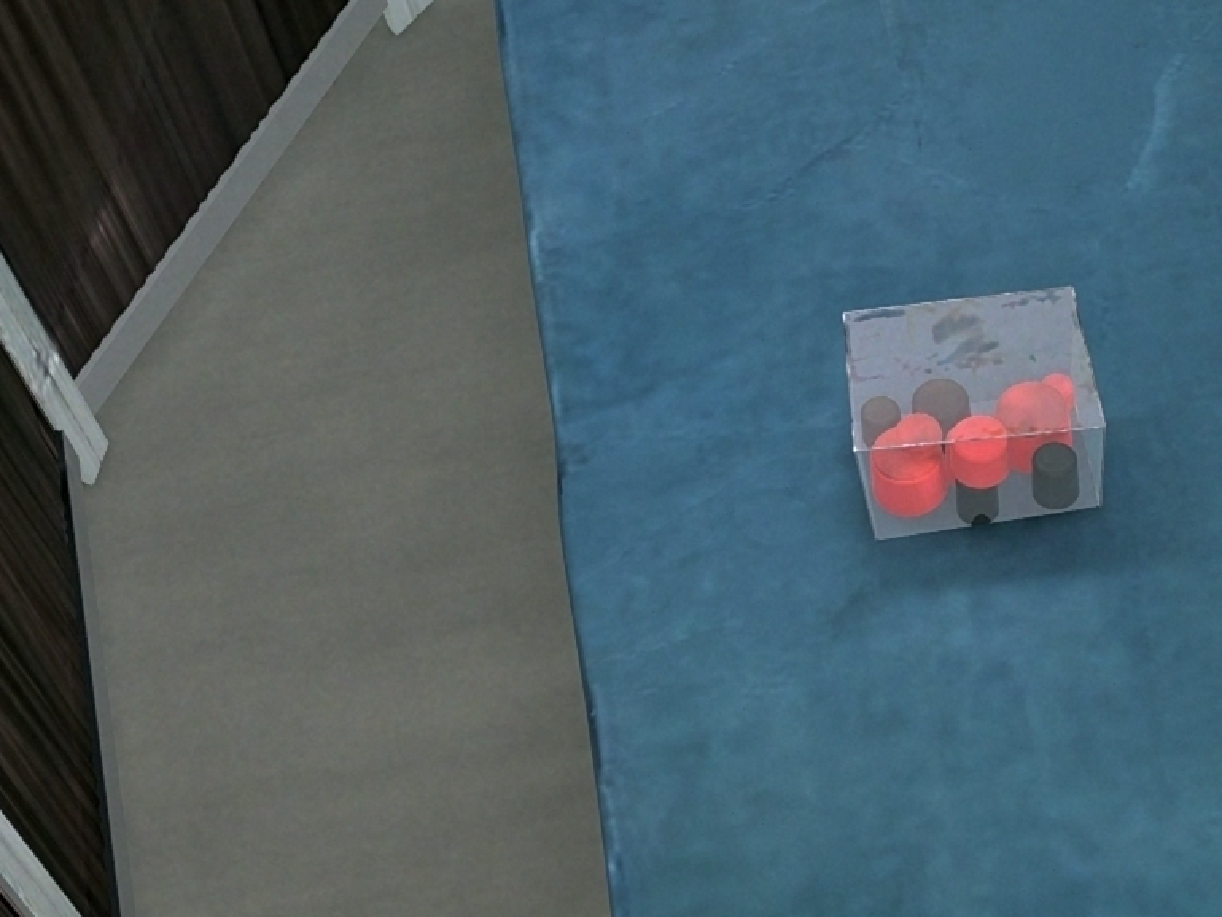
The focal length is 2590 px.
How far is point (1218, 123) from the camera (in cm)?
131.6
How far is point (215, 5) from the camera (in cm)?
224.9
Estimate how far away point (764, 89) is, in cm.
139.2
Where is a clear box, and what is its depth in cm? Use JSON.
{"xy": [1022, 378], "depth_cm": 115.8}
